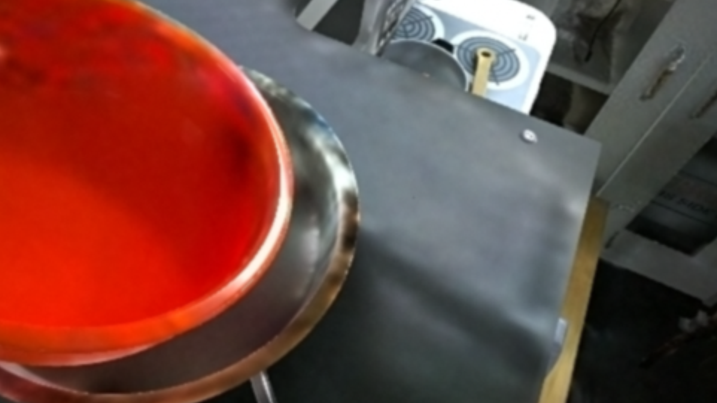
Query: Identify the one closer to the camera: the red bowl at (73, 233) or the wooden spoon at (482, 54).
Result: The red bowl.
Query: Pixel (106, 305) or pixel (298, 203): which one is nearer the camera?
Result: Pixel (106, 305).
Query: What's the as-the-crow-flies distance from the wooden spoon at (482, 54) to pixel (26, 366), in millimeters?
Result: ~765 mm.
